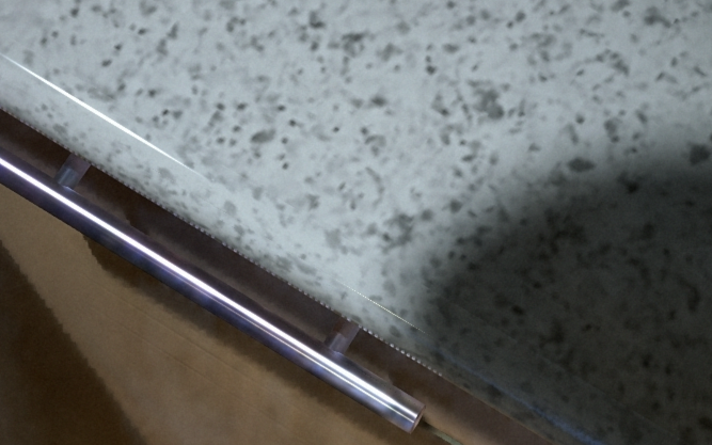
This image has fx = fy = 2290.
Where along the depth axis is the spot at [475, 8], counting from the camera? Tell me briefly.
That's 32.1 in.
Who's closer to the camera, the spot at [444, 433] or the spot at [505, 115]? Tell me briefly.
The spot at [505, 115], it seems.
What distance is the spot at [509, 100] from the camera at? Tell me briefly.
It's 31.5 in away.
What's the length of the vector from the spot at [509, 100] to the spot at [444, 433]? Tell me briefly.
approx 6.9 in
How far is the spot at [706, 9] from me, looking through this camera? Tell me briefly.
About 32.3 in from the camera.
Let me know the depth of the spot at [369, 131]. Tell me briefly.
31.2 in, roughly.
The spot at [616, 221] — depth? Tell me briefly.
30.8 in, roughly.
